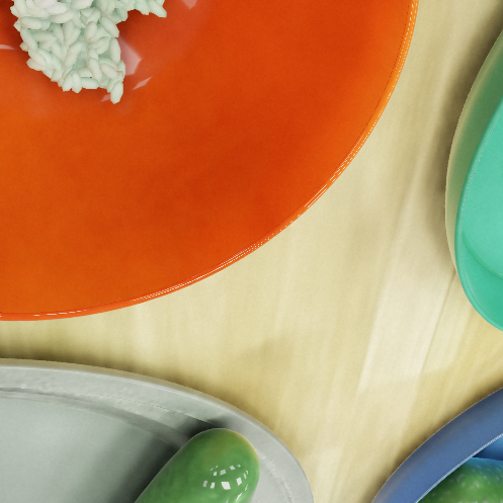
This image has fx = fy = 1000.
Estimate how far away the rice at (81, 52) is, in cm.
18.9
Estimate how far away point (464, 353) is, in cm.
37.2
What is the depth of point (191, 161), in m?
0.202
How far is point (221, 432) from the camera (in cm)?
30.4
